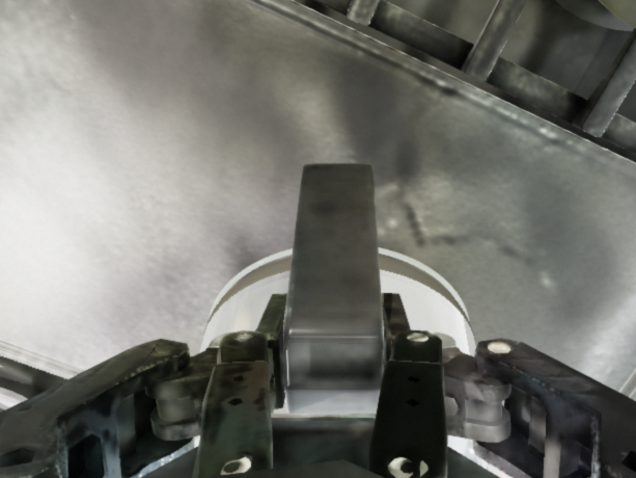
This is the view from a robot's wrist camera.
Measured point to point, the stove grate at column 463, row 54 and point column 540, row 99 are 4.3 cm apart.
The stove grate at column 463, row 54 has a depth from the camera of 25.9 cm.
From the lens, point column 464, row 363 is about 13.7 cm away.
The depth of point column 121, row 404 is 12.9 cm.
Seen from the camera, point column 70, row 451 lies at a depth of 11.9 cm.
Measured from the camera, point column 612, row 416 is 10.1 cm away.
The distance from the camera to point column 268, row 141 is 26.6 cm.
